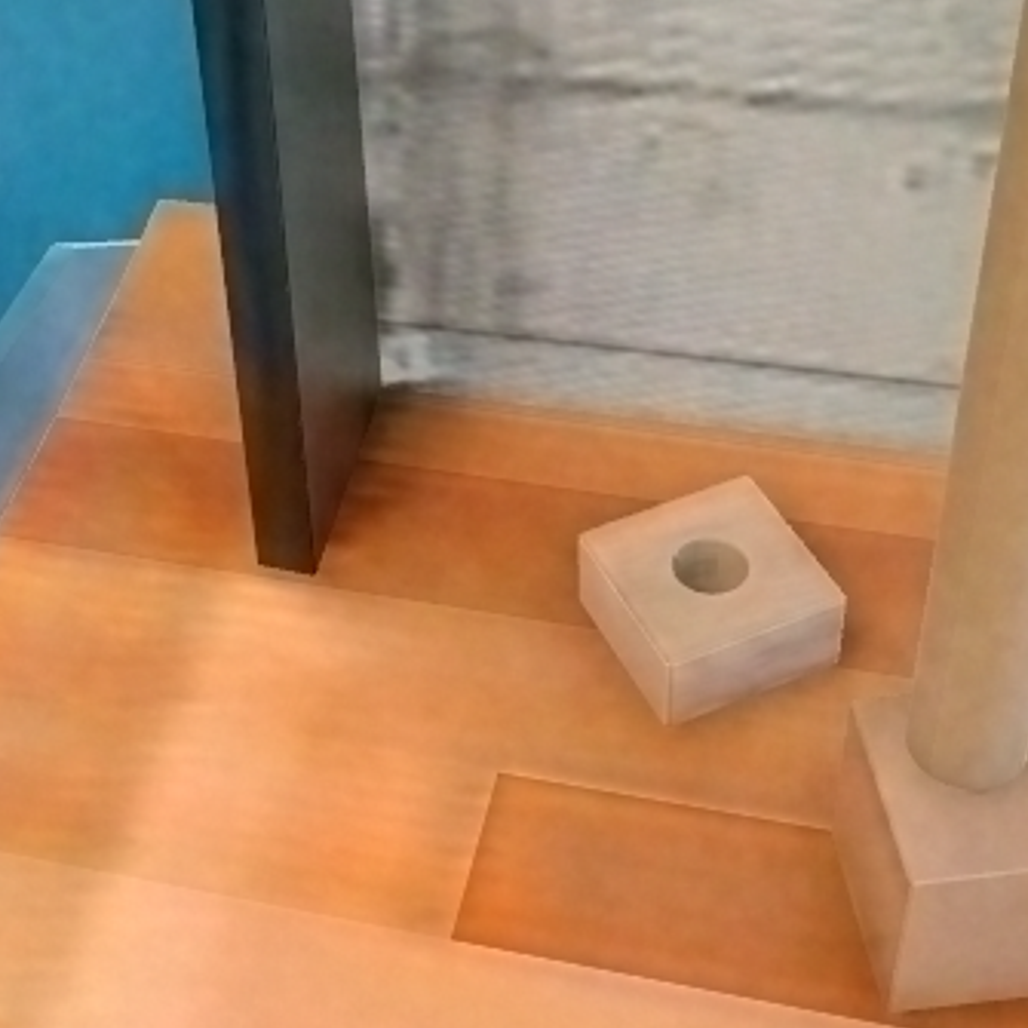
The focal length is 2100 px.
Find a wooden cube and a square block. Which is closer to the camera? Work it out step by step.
Wooden cube: pixel (980, 912), depth ≈ 26.0 cm
Square block: pixel (722, 584), depth ≈ 32.4 cm
Depths: 26.0 < 32.4
Closer: wooden cube
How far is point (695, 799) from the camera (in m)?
0.303
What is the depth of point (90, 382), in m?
0.378
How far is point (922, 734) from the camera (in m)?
0.262
